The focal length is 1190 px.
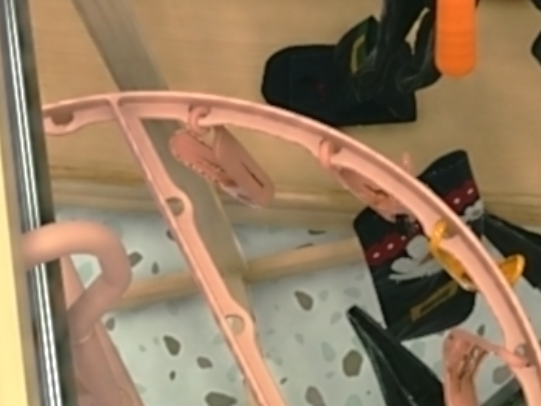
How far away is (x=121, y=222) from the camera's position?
3.126ft

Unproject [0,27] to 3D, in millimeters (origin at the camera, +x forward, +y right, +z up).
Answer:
(367, -83, 54)

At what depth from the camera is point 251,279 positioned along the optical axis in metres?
0.91

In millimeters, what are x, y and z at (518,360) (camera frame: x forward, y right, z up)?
(474, 99, -63)

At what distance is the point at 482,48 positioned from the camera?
3.186 ft

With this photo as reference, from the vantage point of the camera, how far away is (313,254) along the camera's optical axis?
2.937 ft

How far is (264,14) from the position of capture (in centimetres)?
100.7

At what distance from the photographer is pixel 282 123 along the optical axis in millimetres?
534

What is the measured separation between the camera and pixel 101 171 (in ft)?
2.99

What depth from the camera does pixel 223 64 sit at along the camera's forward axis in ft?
3.26

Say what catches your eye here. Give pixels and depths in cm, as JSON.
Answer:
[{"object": "pink round clip hanger", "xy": [358, 171], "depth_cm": 52.2}]
